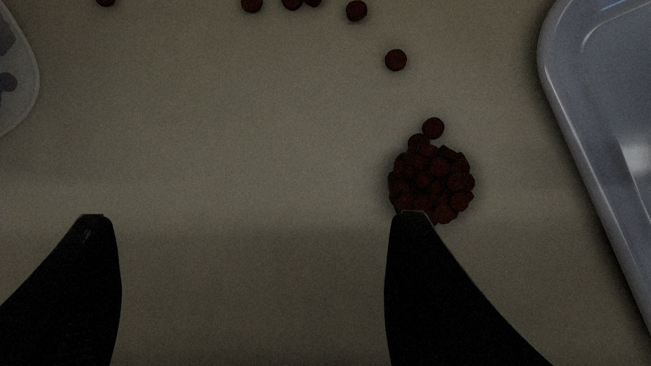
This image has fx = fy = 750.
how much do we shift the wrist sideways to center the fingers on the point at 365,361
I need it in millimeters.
Just about 35 mm to the right.
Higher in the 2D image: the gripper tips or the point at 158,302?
The gripper tips are higher in the 2D image.
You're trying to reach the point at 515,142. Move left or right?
Right, that's it.
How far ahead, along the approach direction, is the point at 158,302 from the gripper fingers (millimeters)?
Roughly 91 mm ahead of the tips.
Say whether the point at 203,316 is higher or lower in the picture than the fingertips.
The point at 203,316 is lower in the picture.
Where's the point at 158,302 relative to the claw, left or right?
That's left.
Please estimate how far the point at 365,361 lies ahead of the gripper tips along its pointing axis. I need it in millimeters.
Still 74 mm.
